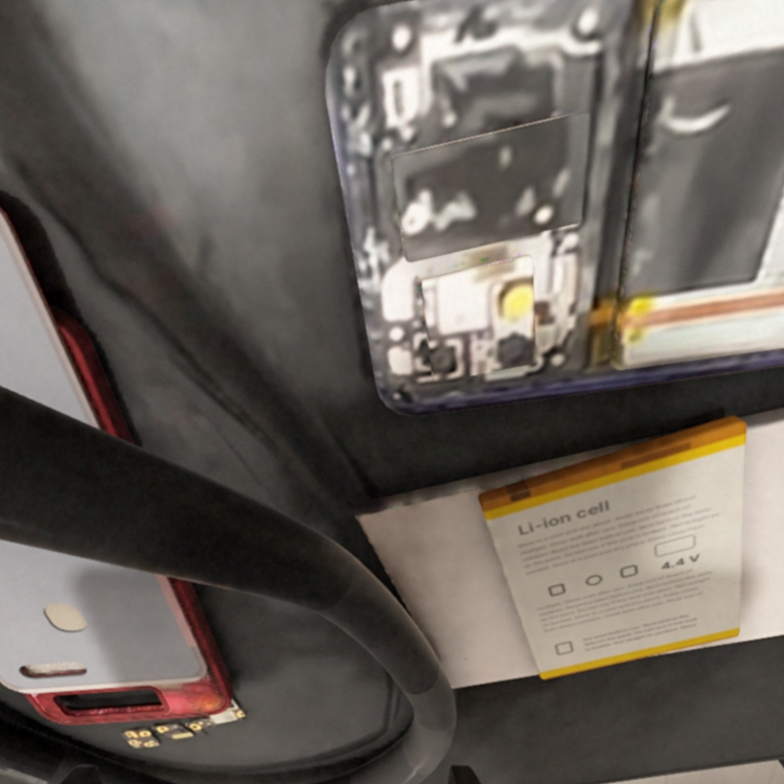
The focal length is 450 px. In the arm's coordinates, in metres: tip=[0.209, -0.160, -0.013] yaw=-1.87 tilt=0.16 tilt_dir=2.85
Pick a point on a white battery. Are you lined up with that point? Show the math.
White battery: at (630, 556)
Where the gripper would land: (294, 565)
Gap right in the image ≈ 0.097 m
Gap up in the image ≈ 0.015 m
Image right, in the arm's axes = (cos(yaw), sin(yaw)) = (cos(-1.87), sin(-1.87)) = (-0.295, -0.956)
Image up, in the arm's axes = (-sin(yaw), cos(yaw)) = (0.956, -0.295)
Move = gap right * image right + gap up * image up = 0.097 * (-0.295, -0.956) + 0.015 * (0.956, -0.295) = (-0.014, -0.097) m
Goal = tip + move = (0.209, -0.160) + (-0.014, -0.097) = (0.195, -0.257) m
Length of the move = sqrt((-0.014)^2 + (-0.097)^2) = 0.098 m
Lined up (within 0.02 m)? 0.098 >= 0.02, so no
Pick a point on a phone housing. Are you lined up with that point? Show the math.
Phone housing: at (591, 220)
Where the gripper would land: (294, 565)
Gap right in the image ≈ 0.062 m
Gap up in the image ≈ 0.104 m
Image right, in the arm's axes = (cos(yaw), sin(yaw)) = (cos(-1.87), sin(-1.87)) = (-0.295, -0.956)
Image up, in the arm's axes = (-sin(yaw), cos(yaw)) = (0.956, -0.295)
Move = gap right * image right + gap up * image up = 0.062 * (-0.295, -0.956) + 0.104 * (0.956, -0.295) = (0.081, -0.090) m
Goal = tip + move = (0.209, -0.160) + (0.081, -0.090) = (0.290, -0.250) m
Length of the move = sqrt(0.081^2 + (-0.090)^2) = 0.121 m
Lined up (within 0.02 m)? 0.121 >= 0.02, so no
